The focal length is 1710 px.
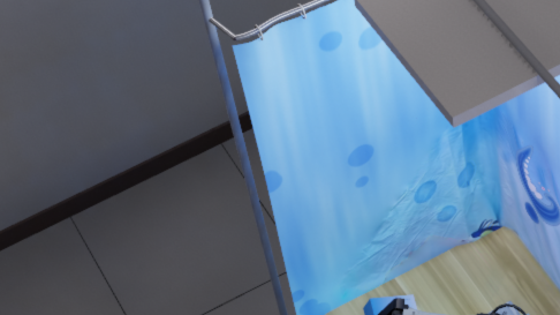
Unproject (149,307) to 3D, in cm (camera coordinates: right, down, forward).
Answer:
(-42.9, 49.1, 559.5)

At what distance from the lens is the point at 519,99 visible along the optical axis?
406.9 centimetres

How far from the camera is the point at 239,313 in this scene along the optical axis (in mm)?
5528

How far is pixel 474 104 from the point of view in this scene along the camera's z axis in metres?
3.21

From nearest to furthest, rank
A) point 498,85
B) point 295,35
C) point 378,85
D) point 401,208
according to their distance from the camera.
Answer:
1. point 498,85
2. point 295,35
3. point 378,85
4. point 401,208

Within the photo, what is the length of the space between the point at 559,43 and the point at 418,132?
0.99 m

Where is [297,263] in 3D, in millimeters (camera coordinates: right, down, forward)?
(46, 272, 4376)

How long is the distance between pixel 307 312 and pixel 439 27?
4.565 ft

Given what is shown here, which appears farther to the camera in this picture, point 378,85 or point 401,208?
point 401,208

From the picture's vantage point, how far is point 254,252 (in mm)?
5676

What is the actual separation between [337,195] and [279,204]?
0.17 meters

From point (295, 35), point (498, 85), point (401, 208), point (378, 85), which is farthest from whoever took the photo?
point (401, 208)

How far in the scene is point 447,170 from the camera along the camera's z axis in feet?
14.45

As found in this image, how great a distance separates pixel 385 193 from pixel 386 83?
400mm

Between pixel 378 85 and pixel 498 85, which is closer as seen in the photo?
pixel 498 85

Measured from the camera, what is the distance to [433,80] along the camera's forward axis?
10.706ft

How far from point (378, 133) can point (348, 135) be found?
9.1 cm

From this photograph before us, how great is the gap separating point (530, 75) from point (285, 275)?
246.7 cm

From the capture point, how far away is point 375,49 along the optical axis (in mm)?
3950

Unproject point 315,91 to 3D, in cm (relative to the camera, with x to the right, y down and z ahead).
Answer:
(8.1, -15.2, 395.1)

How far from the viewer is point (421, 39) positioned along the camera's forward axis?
131.29 inches

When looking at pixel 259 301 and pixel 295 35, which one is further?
pixel 259 301

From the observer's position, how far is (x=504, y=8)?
335.5 centimetres
